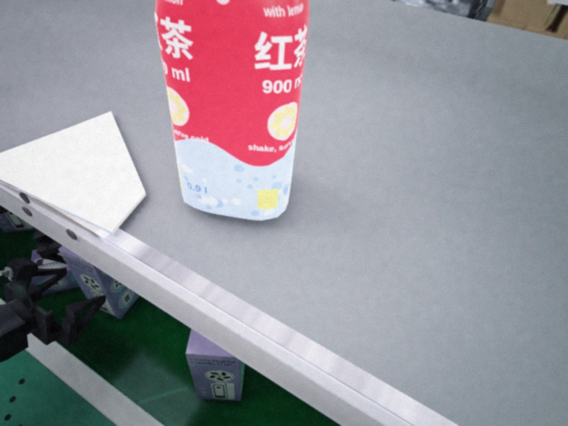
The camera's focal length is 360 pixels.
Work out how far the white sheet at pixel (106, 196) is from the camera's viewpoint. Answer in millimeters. ~278 mm
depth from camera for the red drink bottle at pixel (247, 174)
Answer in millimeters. ~239 mm
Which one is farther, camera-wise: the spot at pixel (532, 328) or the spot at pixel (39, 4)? the spot at pixel (39, 4)
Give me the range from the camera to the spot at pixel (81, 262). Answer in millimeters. ~636 mm
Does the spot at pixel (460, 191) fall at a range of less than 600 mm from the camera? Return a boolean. true
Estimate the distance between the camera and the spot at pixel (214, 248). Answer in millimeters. ~257 mm
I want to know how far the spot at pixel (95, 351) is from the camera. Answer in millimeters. ~709 mm
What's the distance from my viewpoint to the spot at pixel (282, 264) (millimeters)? ~251 mm
